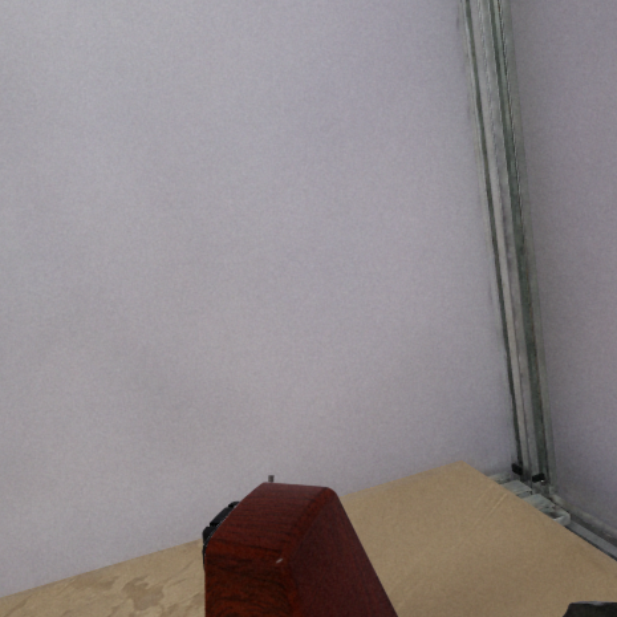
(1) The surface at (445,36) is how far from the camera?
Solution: The depth is 20.7 inches.
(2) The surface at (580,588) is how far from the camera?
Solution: The depth is 15.0 inches.
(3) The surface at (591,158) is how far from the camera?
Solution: The depth is 18.2 inches.
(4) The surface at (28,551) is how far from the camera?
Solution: The depth is 18.4 inches.
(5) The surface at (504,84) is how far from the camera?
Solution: The depth is 20.4 inches.
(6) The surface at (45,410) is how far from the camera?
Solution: The depth is 18.0 inches.
